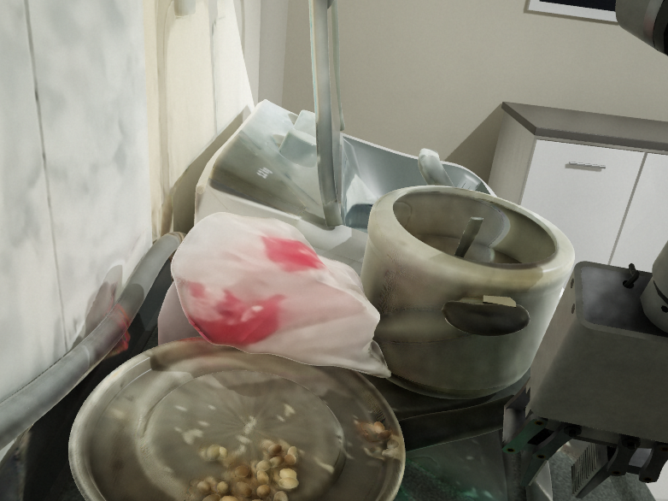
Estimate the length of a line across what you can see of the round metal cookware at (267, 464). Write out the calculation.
Physical span ≈ 21.6 cm
Edges: (74, 421), (397, 493)
Apparent span = √((397 - 74)² + (493 - 421)²) = 331 px
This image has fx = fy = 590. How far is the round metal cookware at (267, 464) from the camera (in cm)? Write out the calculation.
Depth = focal length · physical span / apparent span = 590 · 21.6 / 331 = 38.5 cm
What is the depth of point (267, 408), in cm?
43.9
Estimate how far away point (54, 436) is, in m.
0.436
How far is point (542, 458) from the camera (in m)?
0.397
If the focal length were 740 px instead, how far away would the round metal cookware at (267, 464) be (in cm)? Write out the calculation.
Depth = focal length · physical span / apparent span = 740 · 21.6 / 331 = 48.3 cm
